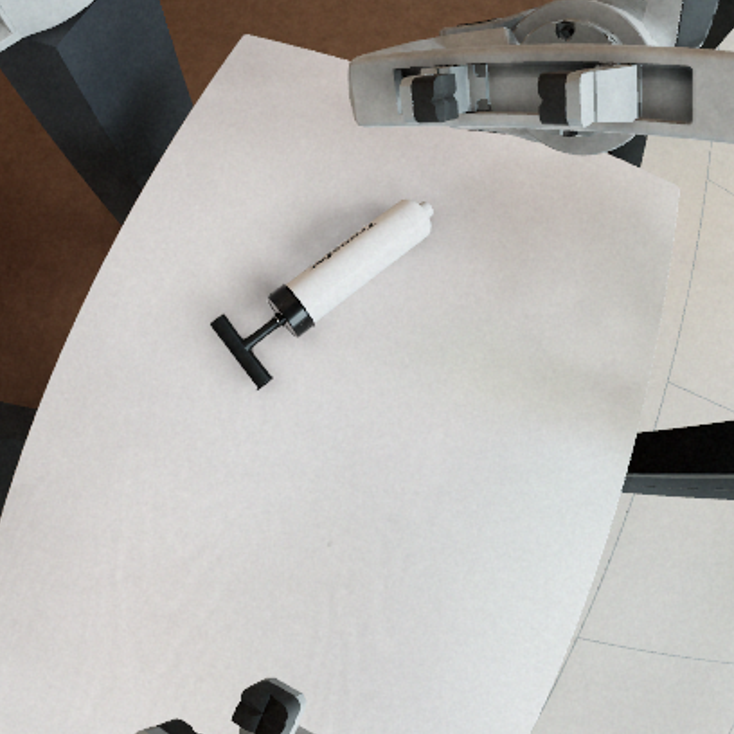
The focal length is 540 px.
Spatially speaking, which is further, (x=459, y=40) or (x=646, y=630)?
(x=646, y=630)

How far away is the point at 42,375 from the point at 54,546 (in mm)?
924

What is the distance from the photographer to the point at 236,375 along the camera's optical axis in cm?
39.5

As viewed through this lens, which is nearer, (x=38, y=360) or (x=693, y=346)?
(x=38, y=360)

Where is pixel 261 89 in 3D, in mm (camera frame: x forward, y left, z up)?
(434, 99, 248)

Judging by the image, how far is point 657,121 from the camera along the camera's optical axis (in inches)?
6.62

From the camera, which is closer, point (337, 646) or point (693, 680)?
point (337, 646)

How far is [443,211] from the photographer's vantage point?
426mm

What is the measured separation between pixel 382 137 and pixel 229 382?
0.793 feet

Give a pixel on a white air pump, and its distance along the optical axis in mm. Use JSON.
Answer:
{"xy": [312, 294], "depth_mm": 370}

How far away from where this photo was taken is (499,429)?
401 millimetres

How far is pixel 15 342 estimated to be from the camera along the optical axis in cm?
112.4

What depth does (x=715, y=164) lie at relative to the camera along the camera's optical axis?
1.340 m

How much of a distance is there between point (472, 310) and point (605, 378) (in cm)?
12.6

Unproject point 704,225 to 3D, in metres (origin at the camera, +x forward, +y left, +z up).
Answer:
(1.298, -0.972, 0.384)

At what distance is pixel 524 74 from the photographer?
194 mm

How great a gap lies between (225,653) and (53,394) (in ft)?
0.782

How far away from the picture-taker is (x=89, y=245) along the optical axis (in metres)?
1.174
